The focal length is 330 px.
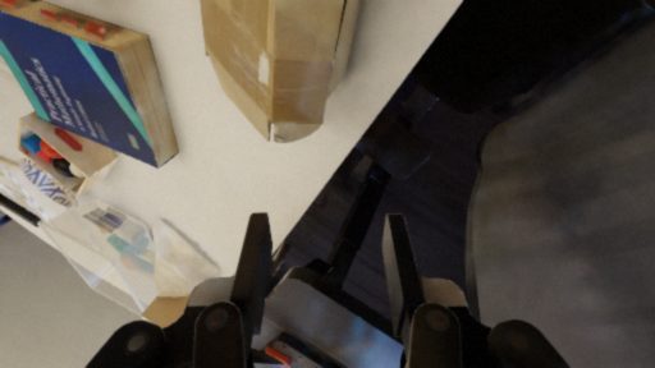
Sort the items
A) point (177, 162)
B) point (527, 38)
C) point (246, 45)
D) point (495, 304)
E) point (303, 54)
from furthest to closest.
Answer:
1. point (177, 162)
2. point (527, 38)
3. point (495, 304)
4. point (246, 45)
5. point (303, 54)

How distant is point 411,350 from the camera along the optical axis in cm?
8.0

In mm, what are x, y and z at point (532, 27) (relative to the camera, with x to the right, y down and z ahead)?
(290, -221, 461)

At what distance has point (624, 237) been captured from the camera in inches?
10.91

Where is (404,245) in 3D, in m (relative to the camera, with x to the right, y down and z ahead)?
(0.026, 0.020, 0.108)

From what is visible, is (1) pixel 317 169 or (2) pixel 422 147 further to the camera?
(2) pixel 422 147

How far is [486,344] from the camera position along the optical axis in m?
0.085

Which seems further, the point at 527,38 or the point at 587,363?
the point at 527,38

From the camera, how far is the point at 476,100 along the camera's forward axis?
566mm

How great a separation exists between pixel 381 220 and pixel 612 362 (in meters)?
1.314

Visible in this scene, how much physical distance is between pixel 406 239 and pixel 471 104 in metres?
0.541

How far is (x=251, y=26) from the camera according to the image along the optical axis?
0.719ft

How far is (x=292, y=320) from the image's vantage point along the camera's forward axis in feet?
1.272

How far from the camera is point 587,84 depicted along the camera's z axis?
0.409 m

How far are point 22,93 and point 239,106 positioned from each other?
0.569 meters

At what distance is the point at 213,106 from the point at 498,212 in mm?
377

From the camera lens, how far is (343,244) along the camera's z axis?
27.46 inches
